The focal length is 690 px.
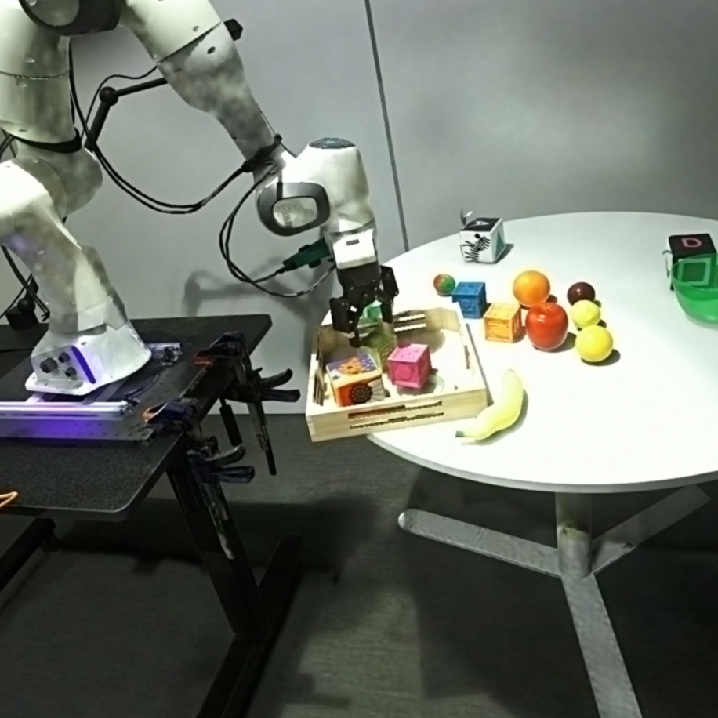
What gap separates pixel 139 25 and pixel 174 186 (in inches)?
48.61

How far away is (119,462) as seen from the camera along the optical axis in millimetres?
1082

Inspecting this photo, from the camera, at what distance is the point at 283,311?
224.5 centimetres

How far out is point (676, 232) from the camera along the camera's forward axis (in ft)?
4.93

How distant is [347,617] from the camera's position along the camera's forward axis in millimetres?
1684

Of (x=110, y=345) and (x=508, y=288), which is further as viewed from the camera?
(x=508, y=288)

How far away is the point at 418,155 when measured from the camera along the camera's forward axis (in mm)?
1858

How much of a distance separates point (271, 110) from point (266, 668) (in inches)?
56.43

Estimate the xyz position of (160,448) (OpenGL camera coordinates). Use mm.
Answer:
(-316, -143, -1095)

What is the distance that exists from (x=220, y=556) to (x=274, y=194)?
79.7cm

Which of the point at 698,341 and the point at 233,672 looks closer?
the point at 698,341

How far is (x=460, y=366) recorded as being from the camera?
3.903 ft

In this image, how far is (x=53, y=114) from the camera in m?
0.99

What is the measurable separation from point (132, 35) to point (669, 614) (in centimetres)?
198.1

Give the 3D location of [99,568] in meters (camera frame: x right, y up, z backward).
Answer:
(-0.754, -0.608, -2.002)

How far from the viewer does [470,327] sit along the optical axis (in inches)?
51.60

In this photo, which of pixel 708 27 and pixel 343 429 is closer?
pixel 343 429
